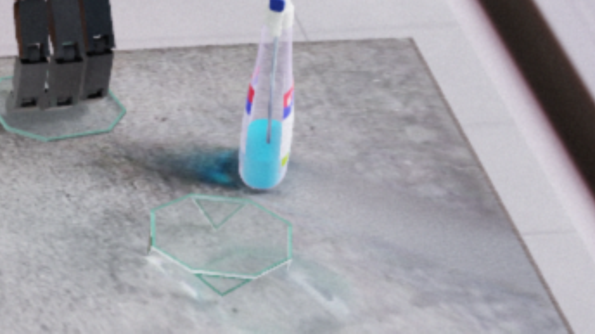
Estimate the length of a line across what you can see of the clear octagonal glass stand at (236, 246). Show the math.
True size ~ 15.1 cm
Opposite edges: (148, 238), (292, 252)
Apparent size = sqrt((292 - 148)**2 + (252 - 238)**2) = 145 px
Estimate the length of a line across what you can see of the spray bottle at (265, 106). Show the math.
True size ~ 5.3 cm
Opposite edges: (245, 104), (293, 109)
Apparent size = sqrt((293 - 245)**2 + (109 - 104)**2) = 48 px
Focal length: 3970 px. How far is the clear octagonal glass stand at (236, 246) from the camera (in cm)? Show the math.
Distance from the camera = focal length * true size / apparent size = 3970 * 15.1 / 145 = 413.4 cm
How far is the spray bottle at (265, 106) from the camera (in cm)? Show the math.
Distance from the camera = focal length * true size / apparent size = 3970 * 5.3 / 48 = 438.4 cm
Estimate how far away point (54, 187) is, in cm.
432.1
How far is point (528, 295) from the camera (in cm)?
420.4
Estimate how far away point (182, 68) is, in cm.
457.1
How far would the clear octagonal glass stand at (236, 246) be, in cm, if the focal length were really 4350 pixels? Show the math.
Distance from the camera = focal length * true size / apparent size = 4350 * 15.1 / 145 = 453.0 cm
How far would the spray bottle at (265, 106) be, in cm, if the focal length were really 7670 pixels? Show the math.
Distance from the camera = focal length * true size / apparent size = 7670 * 5.3 / 48 = 846.9 cm
